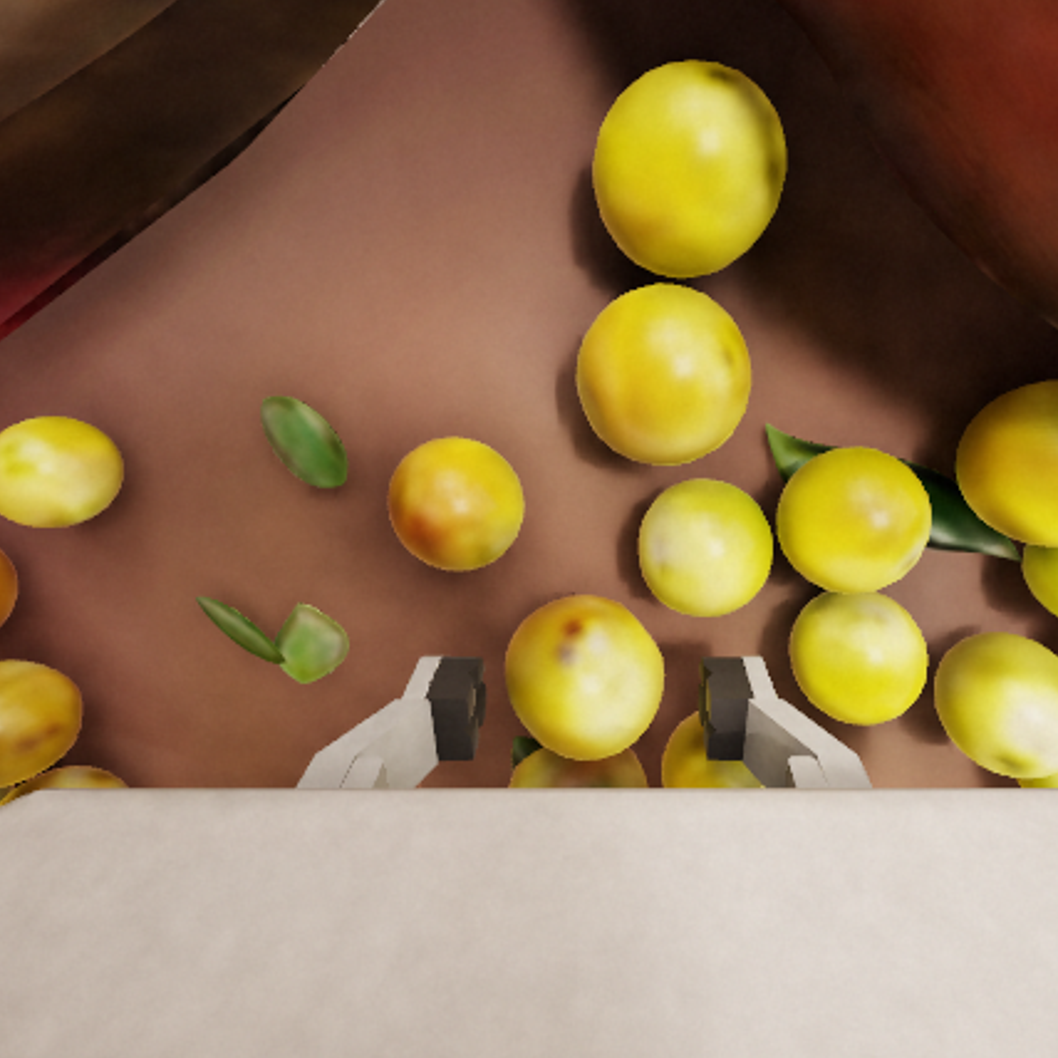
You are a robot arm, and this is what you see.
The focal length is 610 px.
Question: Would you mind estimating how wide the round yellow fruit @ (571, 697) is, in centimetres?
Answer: My estimate is 3.9 centimetres.

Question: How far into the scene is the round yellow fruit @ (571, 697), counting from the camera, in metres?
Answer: Approximately 0.139 metres.

